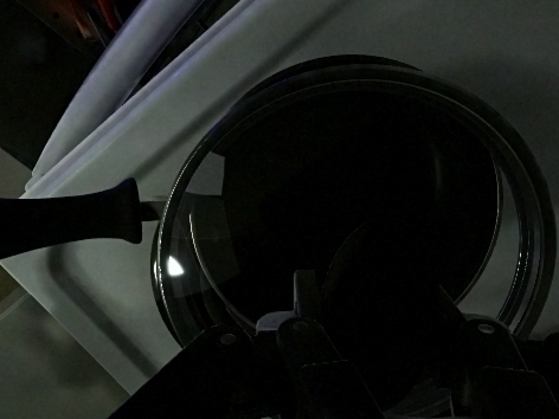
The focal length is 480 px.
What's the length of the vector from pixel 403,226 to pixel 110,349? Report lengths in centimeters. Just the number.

27.0

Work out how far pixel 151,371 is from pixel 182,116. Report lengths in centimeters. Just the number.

18.4

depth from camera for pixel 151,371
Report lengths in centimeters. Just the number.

34.5

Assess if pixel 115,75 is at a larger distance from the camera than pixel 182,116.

yes

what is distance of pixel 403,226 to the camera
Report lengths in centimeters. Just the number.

13.5

